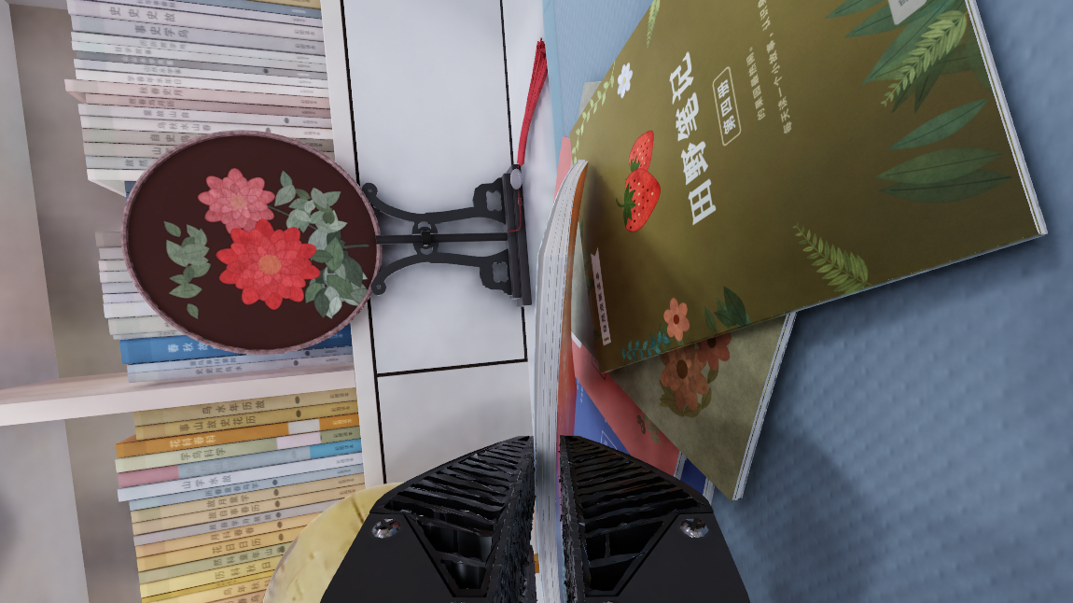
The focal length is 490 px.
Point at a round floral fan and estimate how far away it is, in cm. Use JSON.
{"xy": [270, 237], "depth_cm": 47.4}
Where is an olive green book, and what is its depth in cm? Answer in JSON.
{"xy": [829, 150], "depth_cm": 15.4}
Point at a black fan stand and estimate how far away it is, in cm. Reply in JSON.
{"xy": [518, 241], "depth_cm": 54.2}
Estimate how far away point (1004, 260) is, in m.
0.125
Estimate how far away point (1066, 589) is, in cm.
11.9
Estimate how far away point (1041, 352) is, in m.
0.119
